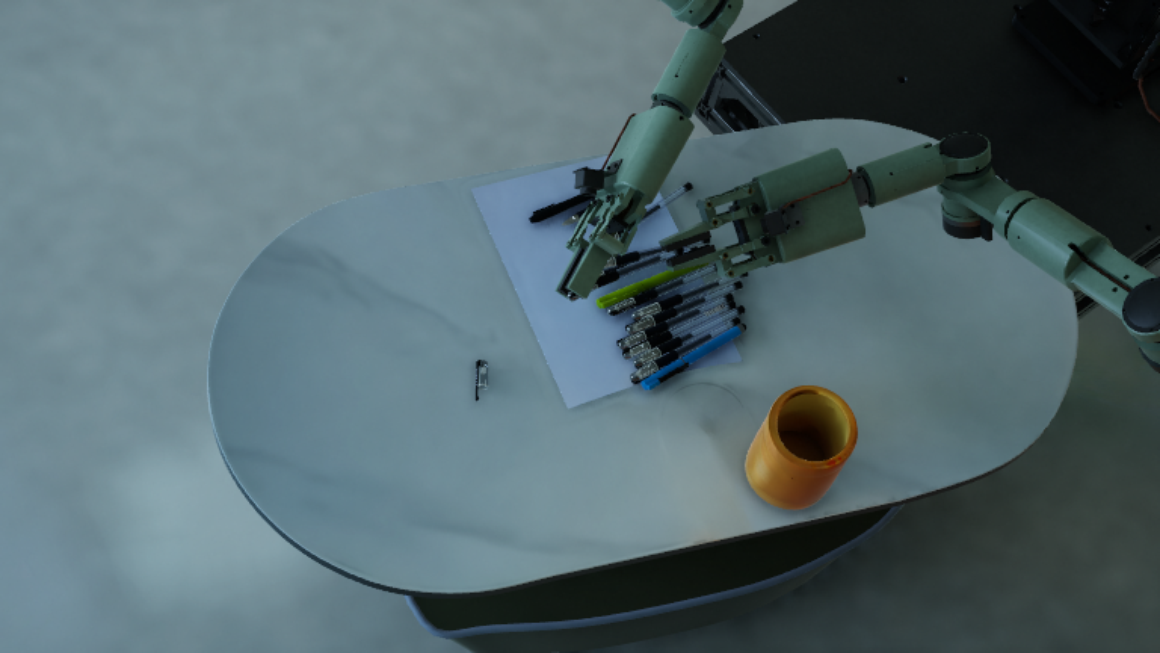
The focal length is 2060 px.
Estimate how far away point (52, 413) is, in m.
2.628
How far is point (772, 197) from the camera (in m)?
2.132
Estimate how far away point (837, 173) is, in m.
2.144
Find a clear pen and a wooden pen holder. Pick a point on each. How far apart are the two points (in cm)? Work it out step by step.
Clear pen: pixel (701, 318), depth ≈ 228.0 cm
Wooden pen holder: pixel (793, 423), depth ≈ 220.0 cm
Offset in the image plane ≈ 14.7 cm
Depth offset = 228.0 - 220.0 = 8.0 cm
Straight-line distance = √(offset in the image plane² + depth offset²) = √(14.7² + 8.0²) = 16.7 cm
